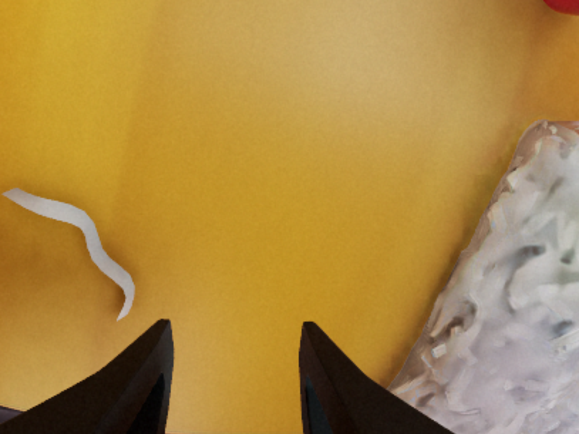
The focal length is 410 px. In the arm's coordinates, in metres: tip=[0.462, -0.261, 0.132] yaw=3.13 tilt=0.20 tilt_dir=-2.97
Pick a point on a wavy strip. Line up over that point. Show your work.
Wavy strip: at (54, 207)
Going straight down, the gripper lands at: (203, 206)
Gap right in the picture ≈ -0.067 m
Gap up in the picture ≈ 0.007 m
Picture right, in the arm's axes = (cos(yaw), sin(yaw)) = (cos(3.13), sin(3.13)) = (-1.000, 0.012)
Picture up, in the arm's axes = (-sin(yaw), cos(yaw)) = (-0.012, -1.000)
Move = gap right * picture right + gap up * picture up = -0.067 * (-1.000, 0.012) + 0.007 * (-0.012, -1.000) = (0.067, -0.008) m
Goal = tip + move = (0.462, -0.261) + (0.067, -0.008) = (0.529, -0.269) m
Distance to move = sqrt(0.067^2 + (-0.008)^2) = 0.067 m
Lined up already (within 0.02 m)? 0.067 >= 0.02, so no
